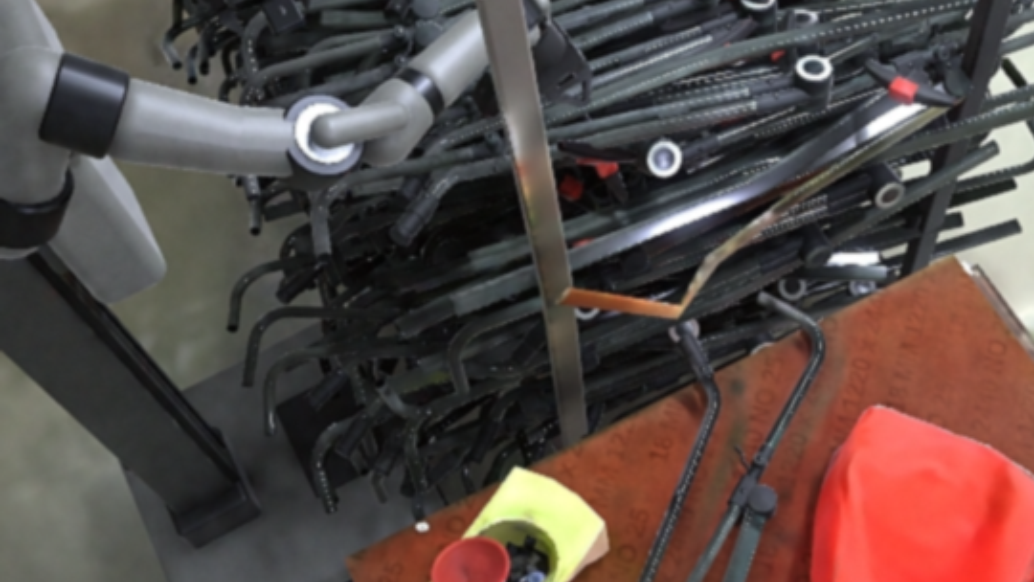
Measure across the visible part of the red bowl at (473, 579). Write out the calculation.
Physical size: about 9.7 cm
Edge pixels: (431, 571), (508, 571)
Size in pixels = 508 - 431 = 77 px
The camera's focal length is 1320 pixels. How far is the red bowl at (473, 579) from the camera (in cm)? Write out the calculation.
Depth = focal length * physical size / size in pixels = 1320 * 9.7 / 77 = 166.3 cm
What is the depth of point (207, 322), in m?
2.687
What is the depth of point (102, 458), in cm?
255.5
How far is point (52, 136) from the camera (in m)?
1.205
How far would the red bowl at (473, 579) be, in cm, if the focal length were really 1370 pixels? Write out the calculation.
Depth = focal length * physical size / size in pixels = 1370 * 9.7 / 77 = 172.6 cm
